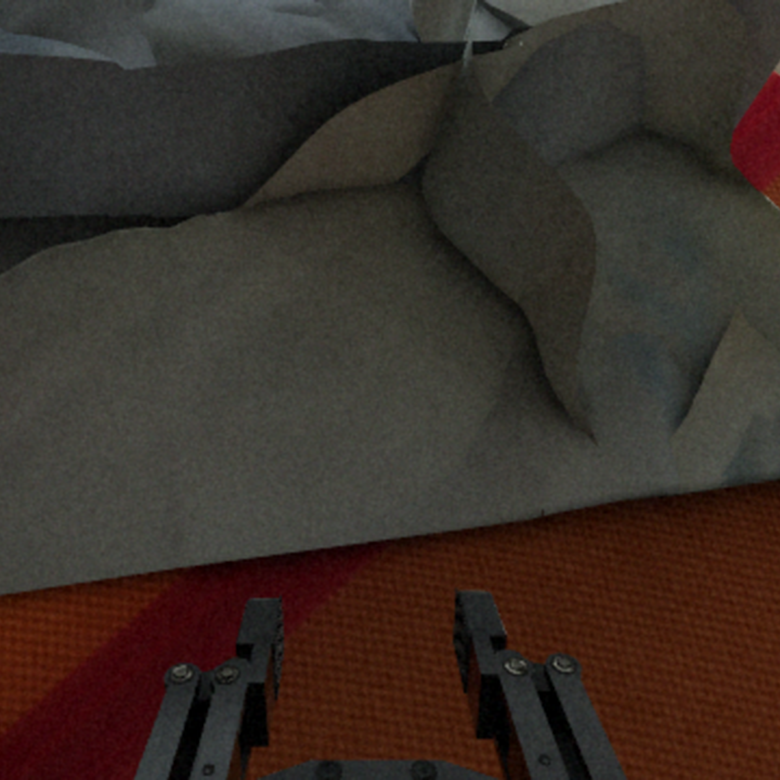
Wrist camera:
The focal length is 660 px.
Tell me the distance from the viewpoint to the spot at (154, 295).
371 mm
In order to align with the spot at (154, 295), should the arm translate left or right?
left
The spot at (313, 211) is on the left or the right of the end effector?
left
How far to go forward till I'm level with the spot at (313, 211)?
267 mm
In camera terms, does the TCP go up or down to point at the spot at (313, 211)?
up
